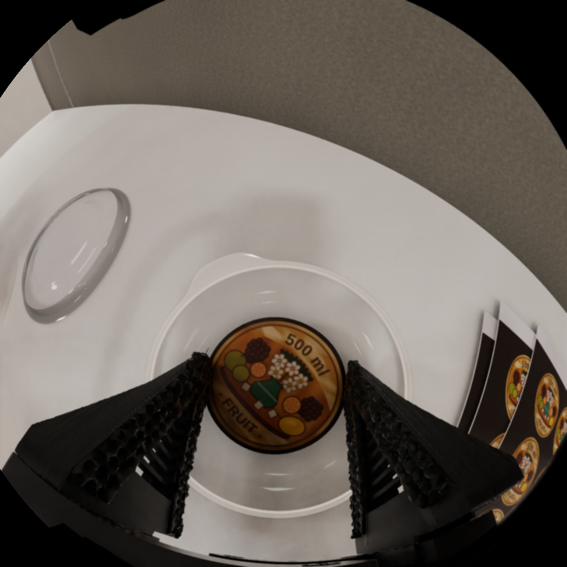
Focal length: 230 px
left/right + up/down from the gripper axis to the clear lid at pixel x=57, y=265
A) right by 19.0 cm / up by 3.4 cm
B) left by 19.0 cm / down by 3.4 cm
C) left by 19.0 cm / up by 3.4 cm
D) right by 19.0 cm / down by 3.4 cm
C) left by 19.0 cm / up by 3.4 cm
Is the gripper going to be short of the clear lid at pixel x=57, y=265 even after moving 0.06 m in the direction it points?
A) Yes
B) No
B) No
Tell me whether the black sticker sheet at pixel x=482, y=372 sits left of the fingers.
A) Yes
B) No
B) No
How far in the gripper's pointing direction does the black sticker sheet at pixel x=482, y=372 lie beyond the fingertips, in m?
0.009 m.
